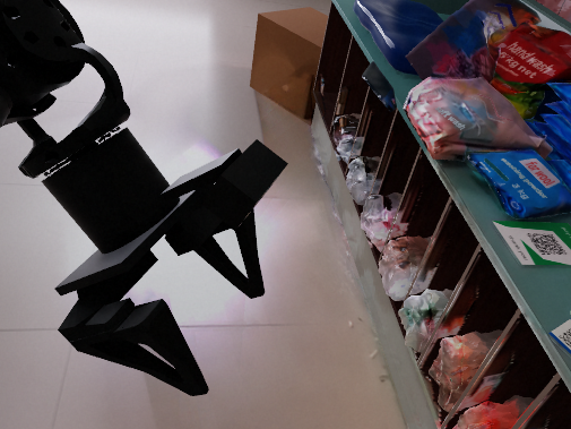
The blue detergent bag @ (527, 188) closer than 2.4 metres to the lens? Yes or no? yes
Which is farther from the spot the photo was taken from, the green qr code card @ (557, 249) or the pink packaged bag @ (448, 129)? Reply in plain English. The pink packaged bag is the farther one.
Say the depth of pixel (45, 8). Reply in plain English. About 0.266 metres.
camera to pixel (413, 104) distance pls
Reply in plain English. 1.140 metres or so.
Where along the depth axis is pixel (122, 159), counting from the camera? Reply in plain English. Maybe 0.289 metres.
How far apart, point to point, are the pink packaged bag @ (448, 129) and the green qr code card @ (557, 249)? Reply in plain English. Roughly 0.336 metres in a straight line.
Is it the case that pixel (88, 137) is closer to the camera than pixel (570, 238)? Yes or no? yes
If you stretched a string from the blue detergent bag @ (527, 188) straight to pixel (88, 137), how long would it be? Reply in plain English. Roughly 0.910 metres.
